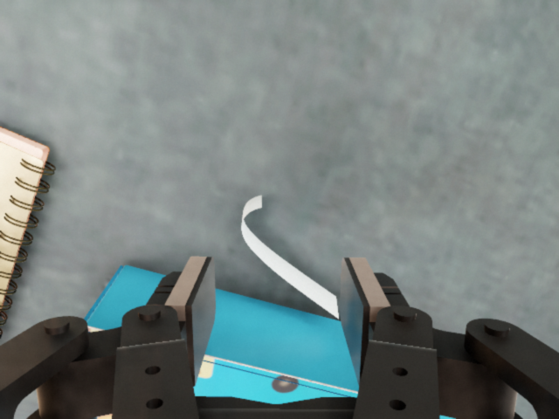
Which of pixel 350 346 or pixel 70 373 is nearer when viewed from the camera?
pixel 70 373

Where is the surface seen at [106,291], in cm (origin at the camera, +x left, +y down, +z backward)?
(7.0, 3.4, -20.4)

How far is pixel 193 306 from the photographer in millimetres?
122

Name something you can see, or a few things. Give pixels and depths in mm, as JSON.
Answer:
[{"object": "tan spiral notebook", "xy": [28, 167], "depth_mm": 206}, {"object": "white curved strip", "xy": [293, 274], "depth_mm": 224}]

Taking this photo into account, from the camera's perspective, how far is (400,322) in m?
0.110

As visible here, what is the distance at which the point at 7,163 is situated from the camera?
0.675ft

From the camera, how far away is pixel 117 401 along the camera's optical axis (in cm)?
7.5

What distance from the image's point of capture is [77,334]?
104 mm

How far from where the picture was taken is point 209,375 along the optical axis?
0.185 metres

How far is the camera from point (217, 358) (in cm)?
18.2

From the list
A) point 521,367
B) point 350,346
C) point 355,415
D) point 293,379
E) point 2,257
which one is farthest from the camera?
point 2,257

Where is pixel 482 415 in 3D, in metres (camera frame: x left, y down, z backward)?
(-0.043, 0.043, -0.106)

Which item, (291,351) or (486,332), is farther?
(291,351)

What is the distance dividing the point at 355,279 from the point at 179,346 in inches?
2.35

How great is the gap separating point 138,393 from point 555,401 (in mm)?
69

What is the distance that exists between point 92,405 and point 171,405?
4.2 cm

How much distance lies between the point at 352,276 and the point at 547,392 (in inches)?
2.32

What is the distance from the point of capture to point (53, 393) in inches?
4.08
